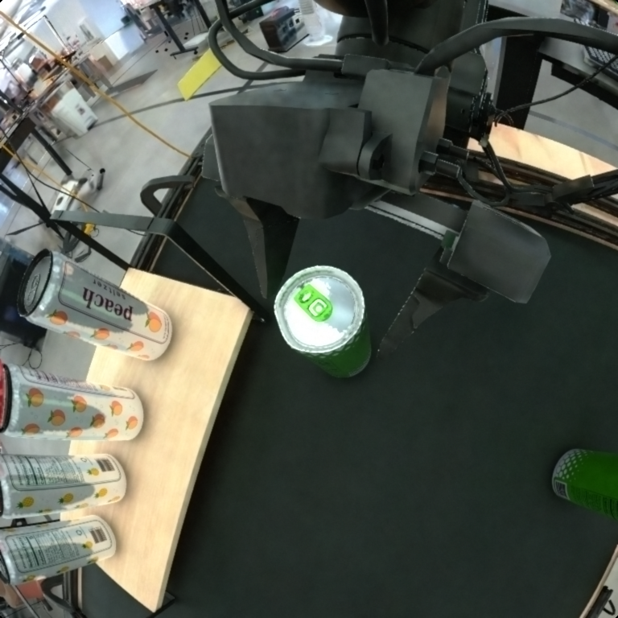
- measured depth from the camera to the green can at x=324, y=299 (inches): 7
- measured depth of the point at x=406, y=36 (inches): 3
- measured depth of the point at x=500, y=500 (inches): 8
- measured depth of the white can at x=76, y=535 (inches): 7
